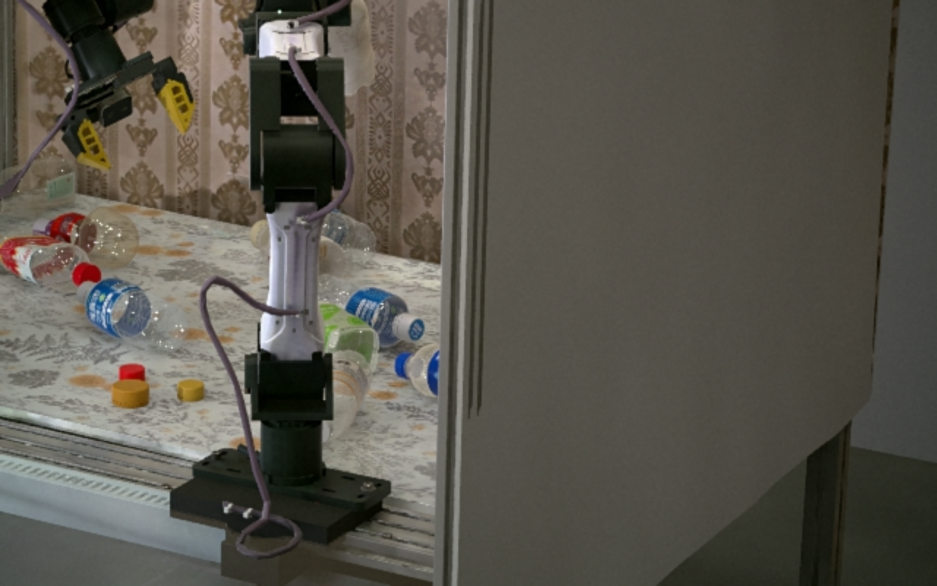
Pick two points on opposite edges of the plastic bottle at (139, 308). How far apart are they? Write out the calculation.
Physical size ≈ 6.2 cm
Edge pixels: (124, 340), (148, 291)
Apparent size = sqrt((148 - 124)^2 + (340 - 291)^2) = 55 px
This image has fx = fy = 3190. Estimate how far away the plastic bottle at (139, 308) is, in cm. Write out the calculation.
Distance from the camera = focal length * physical size / apparent size = 3190 * 6.2 / 55 = 359.6 cm
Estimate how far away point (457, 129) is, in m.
2.735
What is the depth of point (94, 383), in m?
3.533
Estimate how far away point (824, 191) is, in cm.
353.4
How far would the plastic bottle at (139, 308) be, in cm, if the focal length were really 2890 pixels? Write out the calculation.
Distance from the camera = focal length * physical size / apparent size = 2890 * 6.2 / 55 = 325.8 cm
